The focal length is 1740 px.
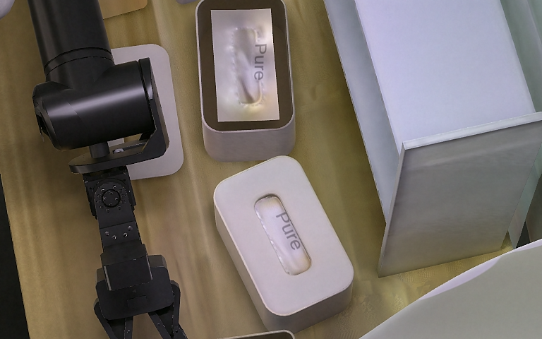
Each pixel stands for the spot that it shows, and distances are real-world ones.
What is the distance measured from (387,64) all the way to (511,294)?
0.559 m

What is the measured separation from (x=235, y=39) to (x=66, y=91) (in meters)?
0.320

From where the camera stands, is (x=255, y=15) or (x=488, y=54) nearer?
(x=488, y=54)

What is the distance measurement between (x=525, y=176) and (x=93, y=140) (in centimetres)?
45.6

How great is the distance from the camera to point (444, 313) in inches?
49.71

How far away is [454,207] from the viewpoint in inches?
73.46

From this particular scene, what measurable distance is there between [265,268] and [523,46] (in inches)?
14.97

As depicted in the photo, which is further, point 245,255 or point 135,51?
point 135,51

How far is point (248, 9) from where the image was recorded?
211.5 centimetres

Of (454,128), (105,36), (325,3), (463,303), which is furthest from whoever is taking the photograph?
(325,3)

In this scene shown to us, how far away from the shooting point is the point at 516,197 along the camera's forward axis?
1884 millimetres

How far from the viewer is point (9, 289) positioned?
2.511 metres

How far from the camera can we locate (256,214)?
1978 mm

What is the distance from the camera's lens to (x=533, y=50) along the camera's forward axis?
1817mm

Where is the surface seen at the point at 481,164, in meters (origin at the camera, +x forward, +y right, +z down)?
(1.761, 0.214, -0.005)

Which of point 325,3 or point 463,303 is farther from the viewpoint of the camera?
point 325,3

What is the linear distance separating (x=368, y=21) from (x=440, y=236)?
11.71 inches

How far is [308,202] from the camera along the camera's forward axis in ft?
6.506

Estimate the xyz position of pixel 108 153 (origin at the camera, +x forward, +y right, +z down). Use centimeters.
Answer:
(184.3, -17.3, -1.7)

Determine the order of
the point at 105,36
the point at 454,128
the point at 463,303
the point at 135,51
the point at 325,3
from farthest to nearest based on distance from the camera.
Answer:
the point at 135,51 → the point at 325,3 → the point at 105,36 → the point at 454,128 → the point at 463,303

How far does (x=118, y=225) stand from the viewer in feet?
5.924

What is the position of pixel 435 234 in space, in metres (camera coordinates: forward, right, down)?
(1.935, 0.183, 0.072)

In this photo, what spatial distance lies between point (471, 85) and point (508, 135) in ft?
0.259
